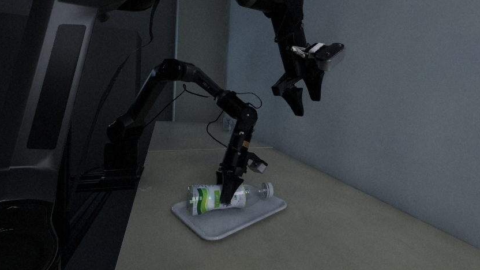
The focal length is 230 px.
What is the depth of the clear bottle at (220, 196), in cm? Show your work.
Actual size: about 21.8 cm
Edge pixels: (185, 201), (269, 191)
Size in the image = sqrt((269 - 185)^2 + (201 - 191)^2) = 85 px
Depth = focal length * actual size / size in the image = 230 * 21.8 / 85 = 59.0 cm
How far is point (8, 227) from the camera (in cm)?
16.8
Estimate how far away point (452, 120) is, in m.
0.544
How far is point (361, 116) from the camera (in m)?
0.793
